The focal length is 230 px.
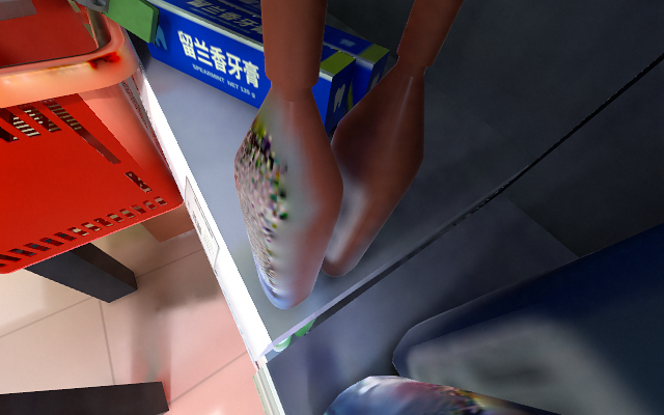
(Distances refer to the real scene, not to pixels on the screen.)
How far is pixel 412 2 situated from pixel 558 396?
35.7cm

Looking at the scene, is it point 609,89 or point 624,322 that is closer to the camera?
point 624,322

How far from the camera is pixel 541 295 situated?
7.2 centimetres

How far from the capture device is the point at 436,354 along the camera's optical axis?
104mm

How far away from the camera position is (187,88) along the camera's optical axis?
0.199 m

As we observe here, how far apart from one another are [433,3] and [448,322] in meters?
0.115

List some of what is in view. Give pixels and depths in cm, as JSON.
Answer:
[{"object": "reddish-brown bottle", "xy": [296, 148], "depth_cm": 4.1}]

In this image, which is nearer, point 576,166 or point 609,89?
point 609,89

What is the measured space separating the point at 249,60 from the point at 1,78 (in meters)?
0.152

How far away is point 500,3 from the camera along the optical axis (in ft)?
0.682

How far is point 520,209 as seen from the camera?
0.260 meters

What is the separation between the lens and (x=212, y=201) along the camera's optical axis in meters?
0.140

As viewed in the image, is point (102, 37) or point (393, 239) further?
point (102, 37)

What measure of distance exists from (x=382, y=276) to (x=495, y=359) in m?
0.300

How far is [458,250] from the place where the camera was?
0.212 m

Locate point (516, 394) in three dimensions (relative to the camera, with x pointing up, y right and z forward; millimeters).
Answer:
(-63, 62, 78)

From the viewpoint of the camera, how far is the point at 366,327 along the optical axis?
0.529ft

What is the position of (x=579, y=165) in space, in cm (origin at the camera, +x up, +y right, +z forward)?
(3.8, 22.3, 20.8)
